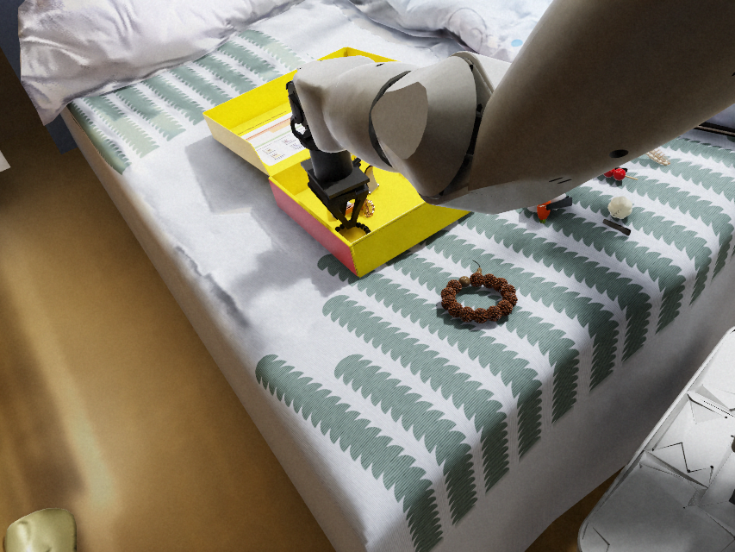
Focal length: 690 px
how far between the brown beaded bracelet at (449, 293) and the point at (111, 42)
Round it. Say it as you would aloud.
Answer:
one hundred five centimetres
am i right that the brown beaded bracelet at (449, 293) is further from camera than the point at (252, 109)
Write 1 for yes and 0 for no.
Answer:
0
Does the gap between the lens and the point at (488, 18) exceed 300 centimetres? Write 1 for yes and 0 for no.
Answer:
0
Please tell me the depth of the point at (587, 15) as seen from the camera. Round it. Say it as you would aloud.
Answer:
thirty-five centimetres
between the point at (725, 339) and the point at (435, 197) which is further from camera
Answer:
the point at (725, 339)
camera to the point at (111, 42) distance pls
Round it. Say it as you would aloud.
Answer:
one hundred fifty-three centimetres
